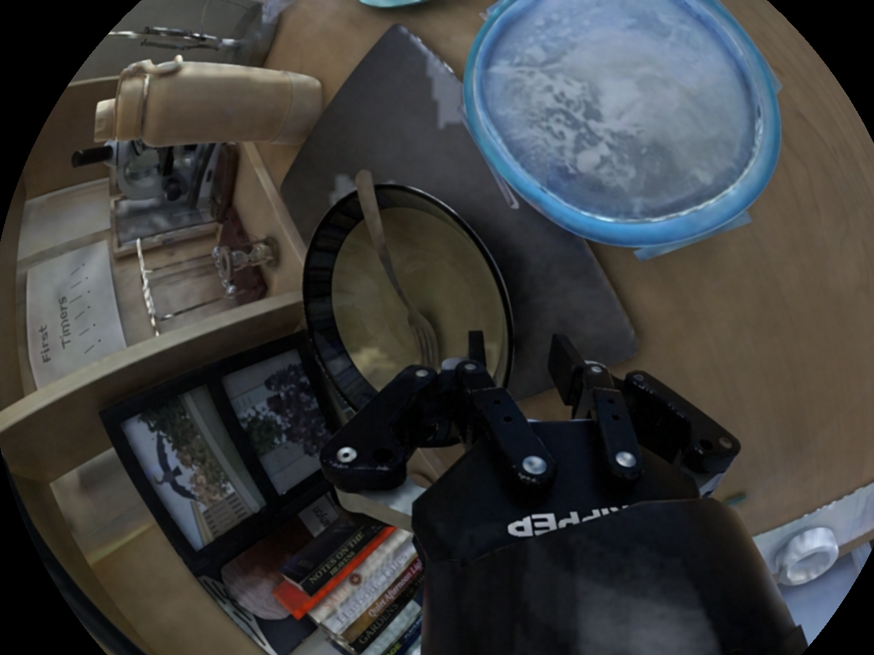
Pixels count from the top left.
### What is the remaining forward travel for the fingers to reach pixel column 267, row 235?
Approximately 0.254m.

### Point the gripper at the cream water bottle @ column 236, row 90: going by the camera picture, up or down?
That's a move up.

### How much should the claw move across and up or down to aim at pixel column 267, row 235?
0.300m left and 0.050m up.

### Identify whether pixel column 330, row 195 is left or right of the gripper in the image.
I'm going with left.

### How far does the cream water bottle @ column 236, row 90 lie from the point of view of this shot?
I'd estimate 0.190m.

